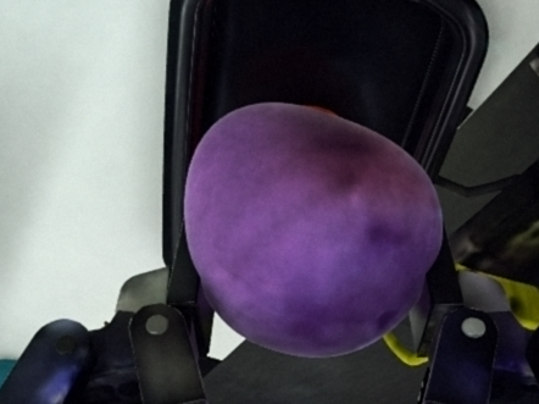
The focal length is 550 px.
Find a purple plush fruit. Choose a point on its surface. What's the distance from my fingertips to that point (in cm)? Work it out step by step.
Where the fingertips would meet: pixel (312, 211), depth ≈ 14.8 cm
Purple plush fruit: pixel (276, 243), depth ≈ 10.6 cm
Forward = object depth − fingertip depth = 10.6 − 14.8 = -4.2 cm
Right of the fingertips ≈ -0.8 cm
Down from the fingertips ≈ 0.2 cm
Total distance = √(forward² + right² + down²) = √((-4.2)² + (-0.8)² + 0.2²) = 4.3 cm
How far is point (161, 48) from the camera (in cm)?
28.6
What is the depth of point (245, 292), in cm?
10.8
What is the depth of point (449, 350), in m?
0.098
